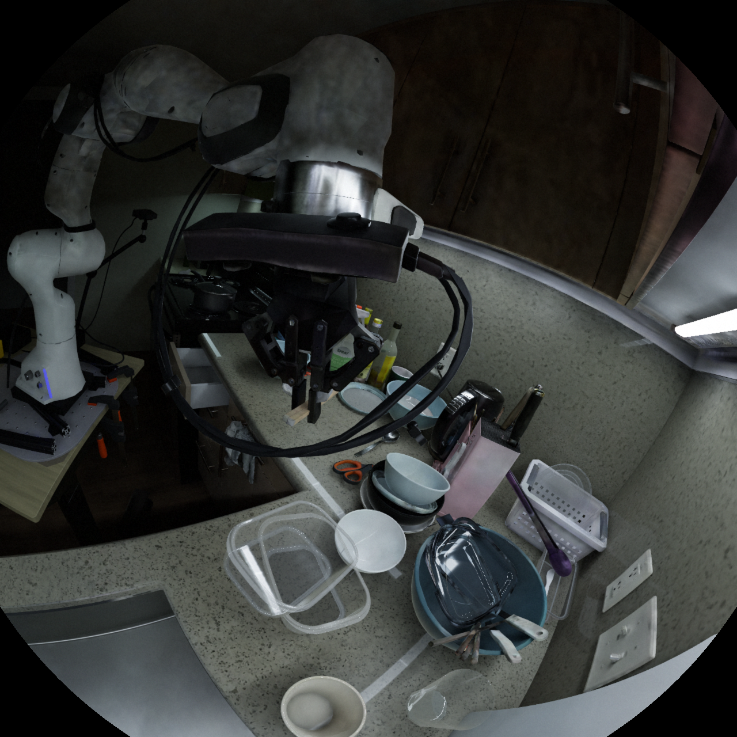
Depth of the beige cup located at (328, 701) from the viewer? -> Approx. 0.216 m.
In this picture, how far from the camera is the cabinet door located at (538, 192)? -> Approx. 0.501 m.
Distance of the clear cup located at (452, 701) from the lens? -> Approx. 0.227 m.
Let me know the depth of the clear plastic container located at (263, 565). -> Approx. 0.321 m.
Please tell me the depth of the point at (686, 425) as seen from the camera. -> Approx. 0.398 m.
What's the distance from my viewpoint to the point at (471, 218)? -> Approx. 0.618 m.
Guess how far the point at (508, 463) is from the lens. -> Approx. 0.547 m.
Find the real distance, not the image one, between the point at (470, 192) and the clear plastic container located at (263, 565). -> Approx. 0.793 m.
